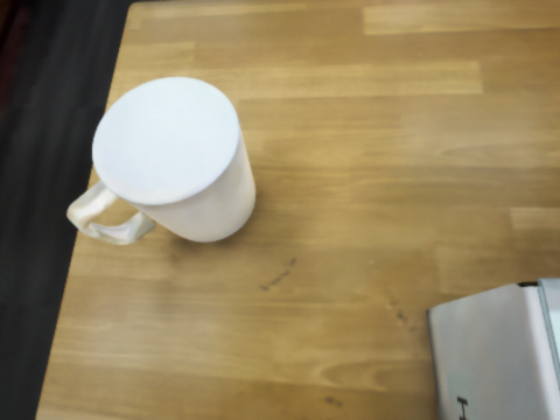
how far away is pixel [284, 326] from the white mug at pixel [173, 128]
In centimeters, please. Roughly is fine.
13 centimetres
Estimate the camera's range to the white mug at pixel [173, 128]. In centimeters, please. Roughly is fine.
19 centimetres
Find the distance between pixel [74, 418] and the camera. In centimeters, please. Roughly is fine.
22 centimetres
Which is the far one, pixel [284, 326] or pixel [298, 83]?
pixel [298, 83]
Order pixel [287, 79] and pixel [329, 240] by distance to the camera: which is closest?
pixel [329, 240]
Has pixel [264, 161] got more than 40 centimetres of space between it and the camera?
nope
